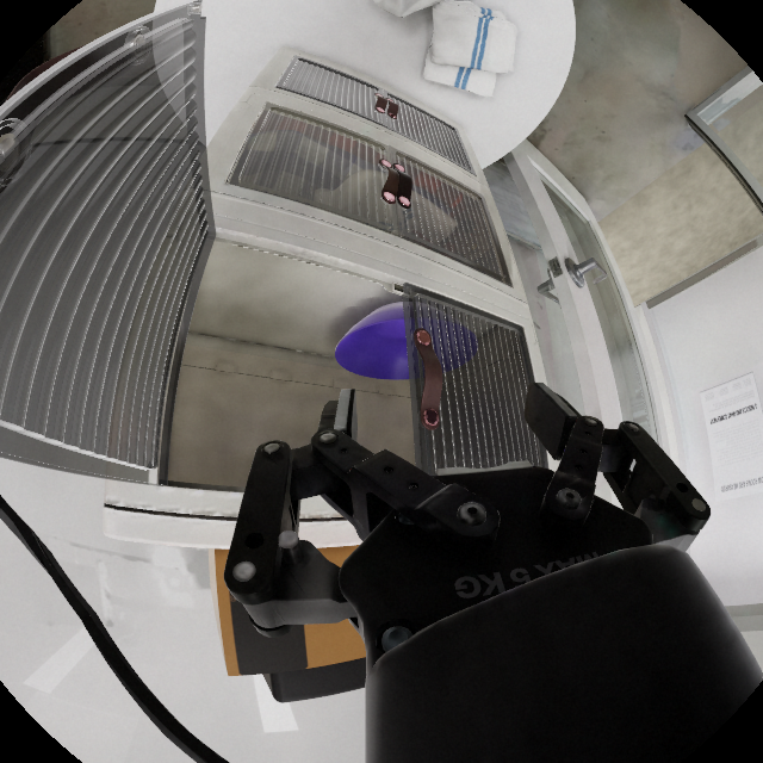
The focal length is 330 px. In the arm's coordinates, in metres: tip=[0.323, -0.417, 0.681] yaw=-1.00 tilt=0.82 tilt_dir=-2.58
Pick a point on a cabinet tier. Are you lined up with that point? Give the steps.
Cabinet tier: at (332, 153)
Spot straight below the gripper: (383, 35)
Offset right in the image ≈ -0.079 m
Offset up in the image ≈ -0.079 m
Image right, in the arm's axes = (cos(yaw), sin(yaw)) = (cos(-1.00), sin(-1.00)) = (0.540, -0.841)
Image up, in the arm's axes = (-sin(yaw), cos(yaw)) = (0.841, 0.540)
Move = offset right × image right + offset up × image up = -0.079 × (0.540, -0.841) + (-0.079) × (0.841, 0.540) = (-0.109, 0.024) m
Goal = tip + move = (0.323, -0.417) + (-0.109, 0.024) = (0.214, -0.393) m
Distance to move = √((-0.109)² + 0.024²) = 0.112 m
Lined up (within 0.02 m)? 0.112 ≥ 0.02, so no
